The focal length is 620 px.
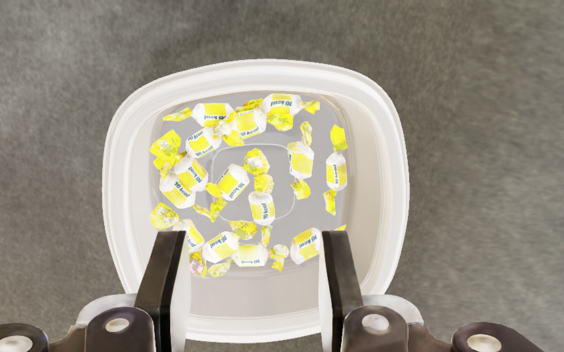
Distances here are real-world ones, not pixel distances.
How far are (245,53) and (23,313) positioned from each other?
0.783 feet

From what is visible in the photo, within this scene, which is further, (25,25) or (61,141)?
(61,141)

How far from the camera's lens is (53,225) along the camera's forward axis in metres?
0.41

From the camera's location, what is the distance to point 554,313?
0.48m

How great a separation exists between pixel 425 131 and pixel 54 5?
0.803 feet

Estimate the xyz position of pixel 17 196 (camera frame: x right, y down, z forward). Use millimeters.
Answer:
(-172, 13, 402)

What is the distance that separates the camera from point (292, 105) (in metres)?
0.39

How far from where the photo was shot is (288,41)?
386 millimetres

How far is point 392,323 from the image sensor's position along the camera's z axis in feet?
0.38

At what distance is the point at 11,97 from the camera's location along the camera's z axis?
0.38m

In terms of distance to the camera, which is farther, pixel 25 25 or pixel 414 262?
pixel 414 262

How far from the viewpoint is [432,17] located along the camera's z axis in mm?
392

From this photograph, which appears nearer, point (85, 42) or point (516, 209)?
point (85, 42)

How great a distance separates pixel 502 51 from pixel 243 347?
274 mm

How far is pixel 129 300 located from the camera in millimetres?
131

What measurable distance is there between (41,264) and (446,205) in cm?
28.2

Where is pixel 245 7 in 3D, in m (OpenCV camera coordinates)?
(-0.022, -0.101, 0.377)

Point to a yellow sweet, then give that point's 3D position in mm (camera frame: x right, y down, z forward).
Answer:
(264, 207), at (-11, 21, 409)
